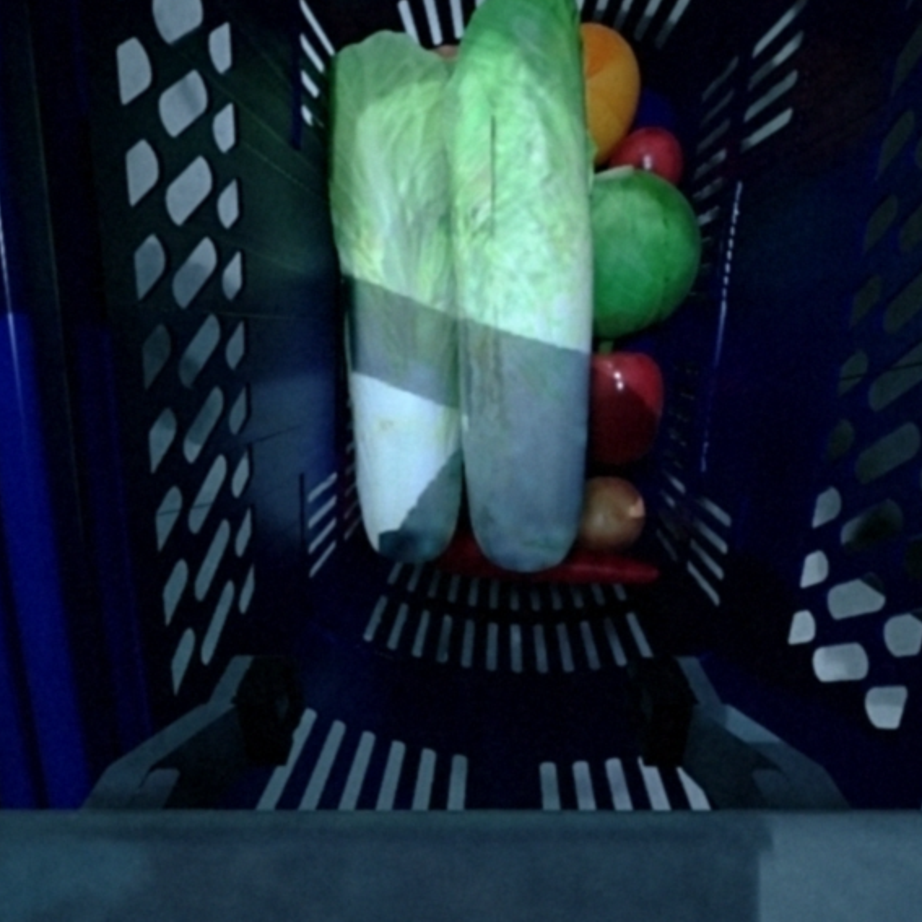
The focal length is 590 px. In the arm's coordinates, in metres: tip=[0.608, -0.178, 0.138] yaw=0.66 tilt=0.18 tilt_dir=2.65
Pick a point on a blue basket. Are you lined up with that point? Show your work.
Blue basket: pixel (31, 652)
Where the gripper would land: (486, 483)
Offset right in the picture ≈ -0.122 m
Offset up in the picture ≈ -0.007 m
Picture right, in the arm's axes = (cos(yaw), sin(yaw)) = (cos(0.66), sin(0.66)) = (0.790, 0.613)
Picture up, in the arm's axes = (-sin(yaw), cos(yaw)) = (-0.613, 0.790)
Move = offset right × picture right + offset up × picture up = -0.122 × (0.790, 0.613) + (-0.007) × (-0.613, 0.790) = (-0.092, -0.080) m
New position = tip + move = (0.608, -0.178) + (-0.092, -0.080) = (0.516, -0.258) m
Length of the move = √((-0.092)² + (-0.080)²) = 0.122 m
Lined up (within 0.02 m)? 0.122 ≥ 0.02, so no
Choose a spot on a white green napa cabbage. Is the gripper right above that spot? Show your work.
White green napa cabbage: pixel (402, 249)
Where the gripper would land: (486, 483)
Offset right in the picture ≈ -0.047 m
Offset up in the picture ≈ 0.125 m
Picture right, in the arm's axes = (cos(yaw), sin(yaw)) = (cos(0.66), sin(0.66)) = (0.790, 0.613)
Picture up, in the arm's axes = (-sin(yaw), cos(yaw)) = (-0.613, 0.790)
Move = offset right × picture right + offset up × picture up = -0.047 × (0.790, 0.613) + 0.125 × (-0.613, 0.790) = (-0.114, 0.070) m
New position = tip + move = (0.608, -0.178) + (-0.114, 0.070) = (0.494, -0.108) m
Length of the move = √((-0.114)² + 0.070²) = 0.134 m
Lined up (within 0.02 m)? 0.134 ≥ 0.02, so no
